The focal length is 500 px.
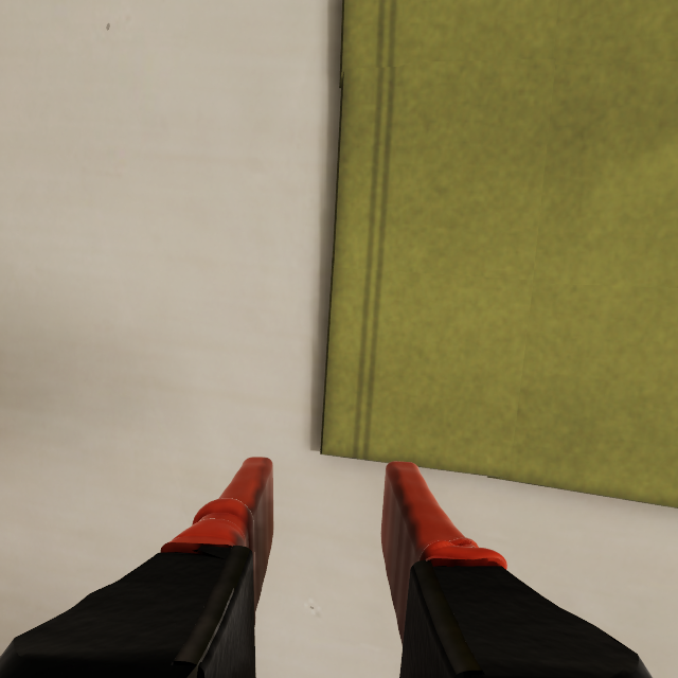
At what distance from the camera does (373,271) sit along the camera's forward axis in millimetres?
189

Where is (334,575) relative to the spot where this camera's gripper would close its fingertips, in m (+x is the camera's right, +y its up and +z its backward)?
(0.000, -0.063, -0.090)

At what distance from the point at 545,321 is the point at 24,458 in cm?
23.8

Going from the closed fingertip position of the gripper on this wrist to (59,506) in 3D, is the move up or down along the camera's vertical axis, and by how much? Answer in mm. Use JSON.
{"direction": "down", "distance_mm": 41}

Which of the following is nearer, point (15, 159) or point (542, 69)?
point (542, 69)

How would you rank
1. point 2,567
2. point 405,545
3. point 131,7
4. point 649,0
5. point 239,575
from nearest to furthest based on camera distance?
point 239,575, point 405,545, point 649,0, point 131,7, point 2,567

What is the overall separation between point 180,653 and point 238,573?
22 mm

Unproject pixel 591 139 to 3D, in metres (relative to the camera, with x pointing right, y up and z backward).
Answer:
(0.086, 0.068, -0.170)

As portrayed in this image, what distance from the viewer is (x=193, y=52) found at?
19.7 cm

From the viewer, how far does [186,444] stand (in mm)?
218

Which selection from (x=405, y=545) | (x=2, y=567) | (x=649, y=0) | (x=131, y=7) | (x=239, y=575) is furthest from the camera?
(x=2, y=567)

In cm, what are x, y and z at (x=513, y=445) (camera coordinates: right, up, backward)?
(6.6, -4.0, -18.7)

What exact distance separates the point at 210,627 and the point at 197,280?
0.541 feet

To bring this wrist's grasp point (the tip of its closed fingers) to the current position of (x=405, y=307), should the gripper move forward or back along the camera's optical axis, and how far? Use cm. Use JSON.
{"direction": "forward", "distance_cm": 6.6}

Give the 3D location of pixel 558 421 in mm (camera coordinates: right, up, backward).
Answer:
(81, -30, -183)

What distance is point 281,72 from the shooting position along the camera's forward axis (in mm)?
192

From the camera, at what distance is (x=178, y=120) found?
0.202 meters

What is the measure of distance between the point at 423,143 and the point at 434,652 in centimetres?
16.3

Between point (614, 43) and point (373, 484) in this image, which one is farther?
point (373, 484)

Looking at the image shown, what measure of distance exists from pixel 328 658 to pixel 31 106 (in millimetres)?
271

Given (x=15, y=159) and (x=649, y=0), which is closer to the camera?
(x=649, y=0)

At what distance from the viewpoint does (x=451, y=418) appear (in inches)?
7.50

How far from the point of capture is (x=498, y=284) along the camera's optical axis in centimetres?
18.1

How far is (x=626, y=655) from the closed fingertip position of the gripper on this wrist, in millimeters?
74

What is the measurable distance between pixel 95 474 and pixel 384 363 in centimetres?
14.4

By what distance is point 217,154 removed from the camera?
0.657 feet

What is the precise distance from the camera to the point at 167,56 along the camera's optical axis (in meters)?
0.199
